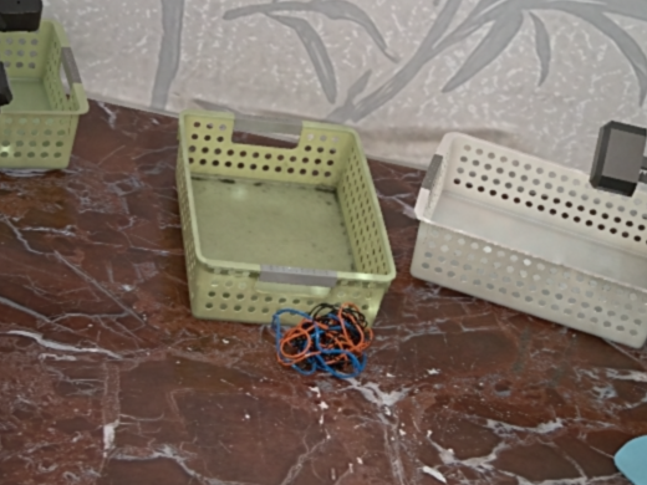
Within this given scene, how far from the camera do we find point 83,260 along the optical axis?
1.860 meters

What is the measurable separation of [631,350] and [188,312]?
492mm

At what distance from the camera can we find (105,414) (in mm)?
1670

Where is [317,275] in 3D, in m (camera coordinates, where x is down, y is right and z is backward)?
(0.033, -0.006, -1.780)

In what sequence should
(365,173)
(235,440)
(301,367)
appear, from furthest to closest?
(365,173), (301,367), (235,440)

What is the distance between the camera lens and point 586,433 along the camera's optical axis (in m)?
1.798

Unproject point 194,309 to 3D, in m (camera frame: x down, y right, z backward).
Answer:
(0.068, -0.132, -1.805)

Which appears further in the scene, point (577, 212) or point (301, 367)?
point (577, 212)

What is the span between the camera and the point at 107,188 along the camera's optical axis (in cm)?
197.8

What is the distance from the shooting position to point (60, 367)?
1.712 m

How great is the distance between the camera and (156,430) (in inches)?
65.61

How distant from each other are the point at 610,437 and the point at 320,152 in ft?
1.778

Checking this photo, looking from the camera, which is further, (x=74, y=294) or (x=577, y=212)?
(x=577, y=212)

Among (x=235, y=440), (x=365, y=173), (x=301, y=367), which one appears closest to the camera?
(x=235, y=440)

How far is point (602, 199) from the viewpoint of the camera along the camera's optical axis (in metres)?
2.065

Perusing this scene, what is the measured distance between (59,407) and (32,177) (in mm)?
384

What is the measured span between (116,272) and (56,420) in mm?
247

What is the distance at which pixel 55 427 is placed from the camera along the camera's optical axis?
5.387 feet

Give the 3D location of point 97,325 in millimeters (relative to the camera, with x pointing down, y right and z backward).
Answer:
(83, -227, -1777)

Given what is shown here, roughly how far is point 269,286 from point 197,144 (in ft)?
0.711

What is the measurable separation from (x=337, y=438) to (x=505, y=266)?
0.318 m

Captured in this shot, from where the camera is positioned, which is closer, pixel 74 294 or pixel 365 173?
pixel 74 294

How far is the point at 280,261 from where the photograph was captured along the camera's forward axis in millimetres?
1926
